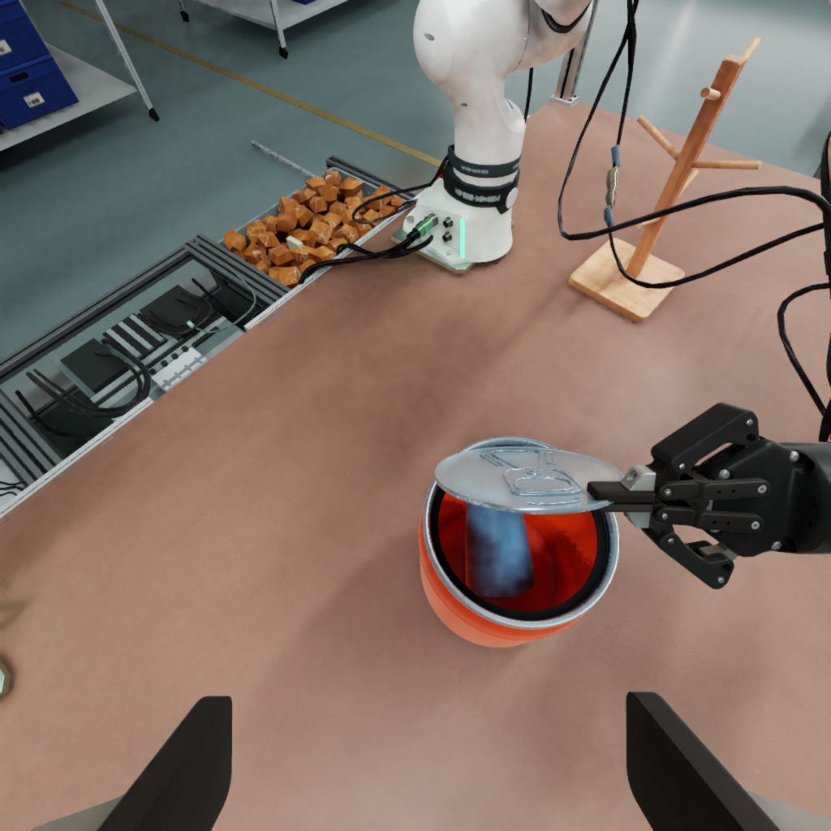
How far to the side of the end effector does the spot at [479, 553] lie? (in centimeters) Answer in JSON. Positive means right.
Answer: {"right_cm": 6.7}
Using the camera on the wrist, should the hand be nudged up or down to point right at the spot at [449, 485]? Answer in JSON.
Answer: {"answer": "up"}
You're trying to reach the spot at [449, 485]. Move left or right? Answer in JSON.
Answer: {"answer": "right"}
